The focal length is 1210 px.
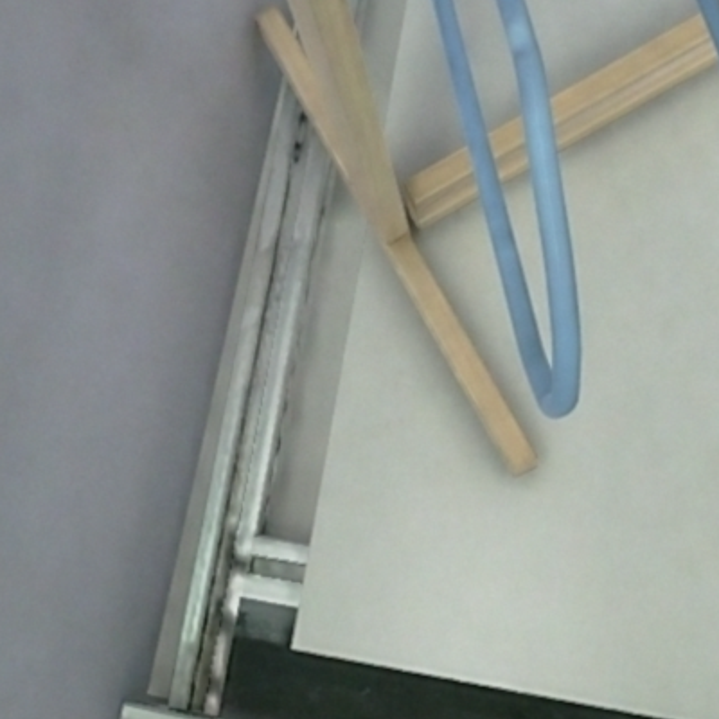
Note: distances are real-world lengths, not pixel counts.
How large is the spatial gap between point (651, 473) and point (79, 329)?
0.888 feet

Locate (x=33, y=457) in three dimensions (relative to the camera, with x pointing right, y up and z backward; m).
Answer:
(-0.124, -0.037, -0.450)

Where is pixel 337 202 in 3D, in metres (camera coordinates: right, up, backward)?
(-0.013, 0.088, -0.683)

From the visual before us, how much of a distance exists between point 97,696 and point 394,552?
0.509 ft

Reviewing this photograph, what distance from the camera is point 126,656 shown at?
1.933 ft

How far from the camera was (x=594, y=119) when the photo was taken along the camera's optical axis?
59.0 cm

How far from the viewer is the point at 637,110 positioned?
0.613 m

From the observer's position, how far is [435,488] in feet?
1.906

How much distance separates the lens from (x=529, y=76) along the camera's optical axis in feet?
0.542

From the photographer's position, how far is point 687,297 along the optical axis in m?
0.587

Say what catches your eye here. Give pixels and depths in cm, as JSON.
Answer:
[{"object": "blue hanger", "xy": [545, 387], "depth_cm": 18.9}]

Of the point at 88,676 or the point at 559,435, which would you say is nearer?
the point at 88,676

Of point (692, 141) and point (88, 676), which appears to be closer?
point (88, 676)

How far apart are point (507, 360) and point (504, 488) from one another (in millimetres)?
62

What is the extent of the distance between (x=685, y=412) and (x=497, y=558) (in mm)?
111

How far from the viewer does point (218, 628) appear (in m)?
0.593

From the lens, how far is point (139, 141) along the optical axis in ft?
1.664
